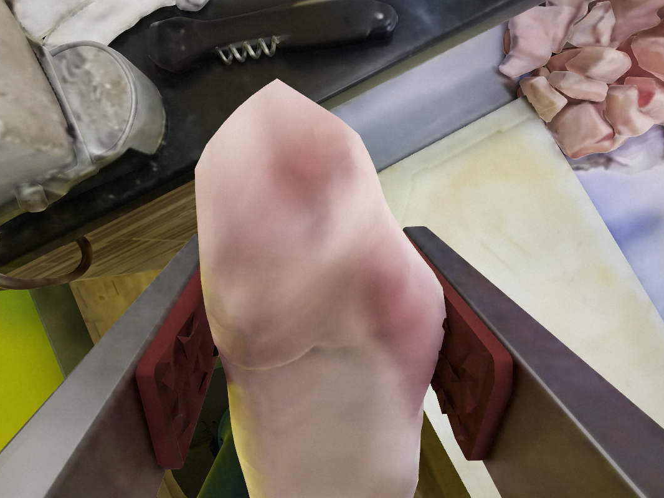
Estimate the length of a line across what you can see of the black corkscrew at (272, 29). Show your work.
True size: about 13.1 cm
Endpoints: (148, 49), (394, 10)
Apparent size = sqrt((394 - 148)^2 + (49 - 10)^2) = 249 px
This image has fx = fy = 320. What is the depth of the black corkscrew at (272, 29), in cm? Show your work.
Distance = focal length * true size / apparent size = 320 * 13.1 / 249 = 16.8 cm
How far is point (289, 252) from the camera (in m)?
0.03
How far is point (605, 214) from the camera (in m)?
0.35
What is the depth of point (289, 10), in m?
0.17
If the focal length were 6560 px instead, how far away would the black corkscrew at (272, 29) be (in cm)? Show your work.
Distance = focal length * true size / apparent size = 6560 * 13.1 / 249 = 345.1 cm
